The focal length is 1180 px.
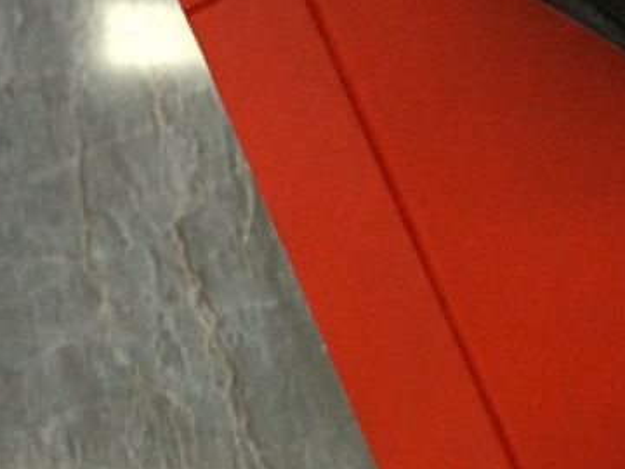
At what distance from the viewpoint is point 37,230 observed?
22.9 centimetres

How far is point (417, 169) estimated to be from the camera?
0.676ft

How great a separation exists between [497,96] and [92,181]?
0.079 m

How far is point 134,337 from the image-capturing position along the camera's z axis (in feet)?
0.727

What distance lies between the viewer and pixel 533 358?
0.198m

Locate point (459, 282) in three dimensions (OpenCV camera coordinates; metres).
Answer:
(0.025, 0.008, 0.202)

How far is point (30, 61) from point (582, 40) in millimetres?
106

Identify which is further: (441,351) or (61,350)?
(61,350)

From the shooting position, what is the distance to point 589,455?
0.636 ft

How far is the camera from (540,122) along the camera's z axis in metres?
0.200

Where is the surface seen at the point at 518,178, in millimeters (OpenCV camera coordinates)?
(35, -10, 201)

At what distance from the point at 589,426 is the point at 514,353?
17 mm

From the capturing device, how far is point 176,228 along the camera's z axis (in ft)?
0.725

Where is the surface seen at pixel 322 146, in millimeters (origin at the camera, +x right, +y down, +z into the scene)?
(2, -16, 211)

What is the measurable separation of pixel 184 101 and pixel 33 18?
3.7 cm

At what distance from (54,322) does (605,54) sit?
11.3 cm

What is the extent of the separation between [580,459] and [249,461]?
59 mm

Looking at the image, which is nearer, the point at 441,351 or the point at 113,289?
the point at 441,351

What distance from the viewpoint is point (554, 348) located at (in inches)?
7.75

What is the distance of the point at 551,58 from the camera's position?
20.1cm
